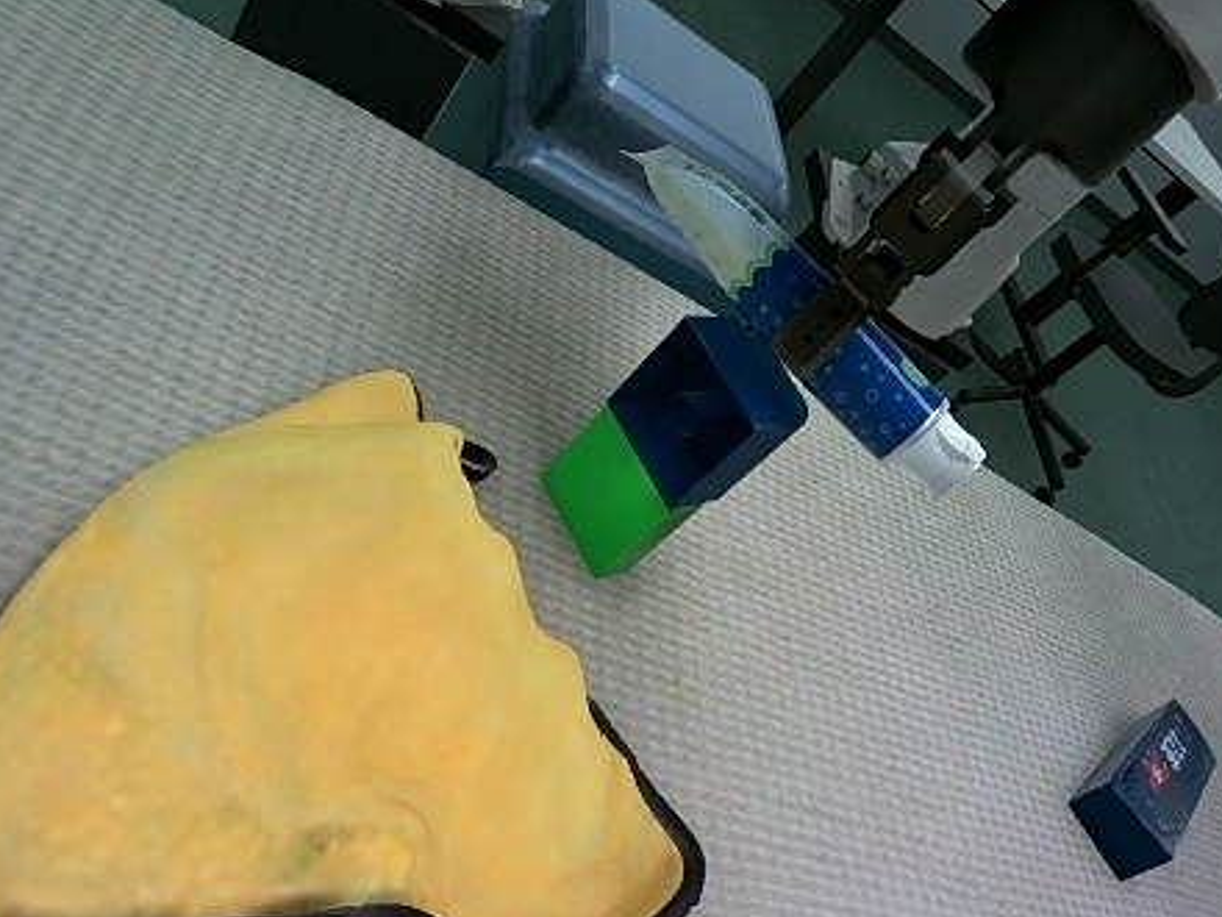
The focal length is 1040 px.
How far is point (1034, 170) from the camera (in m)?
0.831
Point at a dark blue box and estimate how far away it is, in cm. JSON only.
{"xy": [1156, 779], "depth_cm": 69.1}
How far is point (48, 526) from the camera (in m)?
0.365
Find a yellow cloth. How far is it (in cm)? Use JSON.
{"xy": [248, 746], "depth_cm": 33.4}
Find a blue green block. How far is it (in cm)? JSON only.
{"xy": [704, 368], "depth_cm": 50.0}
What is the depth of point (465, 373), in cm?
54.3
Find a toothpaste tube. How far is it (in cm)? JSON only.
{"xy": [701, 195], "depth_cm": 42.1}
